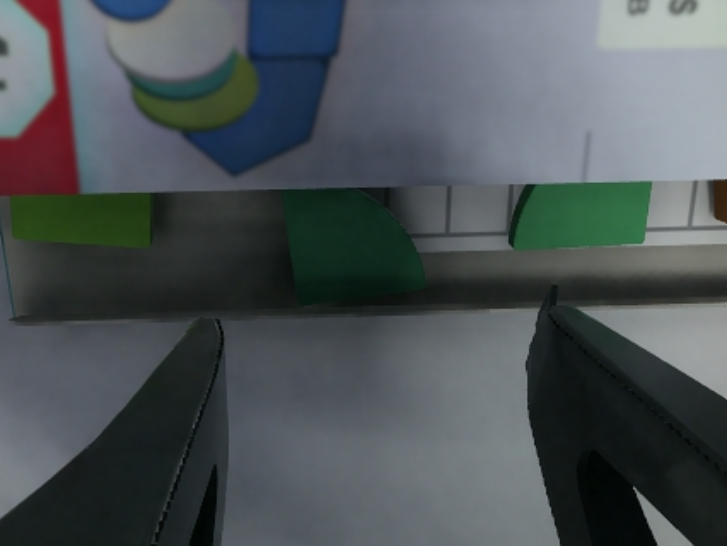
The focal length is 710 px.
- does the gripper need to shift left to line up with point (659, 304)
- Nope.
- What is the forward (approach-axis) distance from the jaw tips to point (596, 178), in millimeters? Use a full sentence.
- Measured along the approach axis, the fingertips are short of point (596, 178) by 24 mm.
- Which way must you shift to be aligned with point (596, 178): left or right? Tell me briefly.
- In this image, point (596, 178) sits on the gripper's right.
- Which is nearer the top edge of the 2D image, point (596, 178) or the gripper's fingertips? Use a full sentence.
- Point (596, 178) is nearer the top of the 2D image than the gripper's fingertips.
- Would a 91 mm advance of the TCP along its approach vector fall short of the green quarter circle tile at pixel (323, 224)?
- Nope.
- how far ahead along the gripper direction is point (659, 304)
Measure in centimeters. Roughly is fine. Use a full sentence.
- In the pointing direction, the distance still to close between the jaws and point (659, 304) is 3 cm.
